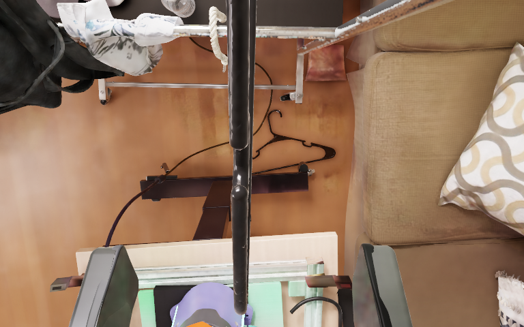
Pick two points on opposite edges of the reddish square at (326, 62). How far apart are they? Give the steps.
Real span ≈ 13.1 cm
Opposite edges: (308, 63), (343, 62)
Span in pixels = √((343 − 308)² + (63 − 62)²) = 35 px
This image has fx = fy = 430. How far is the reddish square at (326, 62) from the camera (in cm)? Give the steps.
Distance from the camera = focal length × real span ÷ span in pixels = 430 × 13.1 ÷ 35 = 160.9 cm
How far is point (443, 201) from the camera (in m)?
1.219
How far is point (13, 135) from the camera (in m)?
1.666
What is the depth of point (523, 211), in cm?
107.8
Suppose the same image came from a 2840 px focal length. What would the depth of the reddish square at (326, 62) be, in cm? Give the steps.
Distance from the camera = focal length × real span ÷ span in pixels = 2840 × 13.1 ÷ 35 = 1063.0 cm
